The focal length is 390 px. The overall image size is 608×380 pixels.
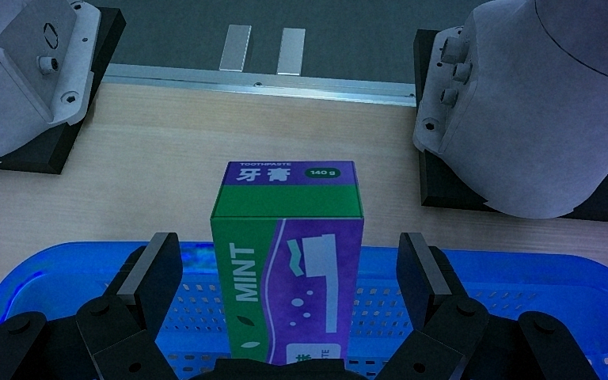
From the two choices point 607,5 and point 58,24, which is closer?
point 607,5

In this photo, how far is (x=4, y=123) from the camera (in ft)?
1.085

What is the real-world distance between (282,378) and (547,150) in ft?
0.855

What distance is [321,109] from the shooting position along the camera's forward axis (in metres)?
0.399

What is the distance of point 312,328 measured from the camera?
17.2 cm

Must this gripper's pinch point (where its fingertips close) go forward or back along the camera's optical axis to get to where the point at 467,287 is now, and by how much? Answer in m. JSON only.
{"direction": "forward", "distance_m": 0.062}

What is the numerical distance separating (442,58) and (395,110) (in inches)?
2.74

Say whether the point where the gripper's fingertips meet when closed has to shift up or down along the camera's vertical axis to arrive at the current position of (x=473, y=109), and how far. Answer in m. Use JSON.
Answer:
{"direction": "up", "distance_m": 0.082}

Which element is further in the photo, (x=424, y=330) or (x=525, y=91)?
(x=525, y=91)

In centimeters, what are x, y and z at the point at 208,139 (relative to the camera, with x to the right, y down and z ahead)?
(-9.3, -4.9, 38.1)

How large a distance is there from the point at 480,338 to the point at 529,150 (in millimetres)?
222

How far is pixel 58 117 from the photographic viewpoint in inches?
14.18

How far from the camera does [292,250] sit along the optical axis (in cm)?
14.7

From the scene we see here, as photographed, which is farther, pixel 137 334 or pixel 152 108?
pixel 152 108

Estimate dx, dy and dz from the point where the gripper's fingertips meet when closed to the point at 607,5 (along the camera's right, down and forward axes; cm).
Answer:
(15.6, -11.3, 3.5)

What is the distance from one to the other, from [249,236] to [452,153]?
0.801 ft

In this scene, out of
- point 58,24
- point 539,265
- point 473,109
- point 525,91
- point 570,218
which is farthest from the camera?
point 58,24

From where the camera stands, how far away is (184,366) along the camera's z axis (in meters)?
0.284

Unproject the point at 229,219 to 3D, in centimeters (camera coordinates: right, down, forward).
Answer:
(-2.7, 1.1, 13.9)

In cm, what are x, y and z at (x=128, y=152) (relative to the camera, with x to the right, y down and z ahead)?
(-16.8, -3.6, 37.4)

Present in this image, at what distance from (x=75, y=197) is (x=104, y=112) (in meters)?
0.096

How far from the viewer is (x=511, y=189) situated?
0.311m

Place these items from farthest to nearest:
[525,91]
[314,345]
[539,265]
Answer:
[525,91], [539,265], [314,345]

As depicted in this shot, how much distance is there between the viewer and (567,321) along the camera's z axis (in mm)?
238

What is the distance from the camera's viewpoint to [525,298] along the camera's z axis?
0.230 m

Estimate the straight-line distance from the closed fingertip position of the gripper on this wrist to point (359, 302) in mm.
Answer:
103

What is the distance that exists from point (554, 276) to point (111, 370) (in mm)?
220
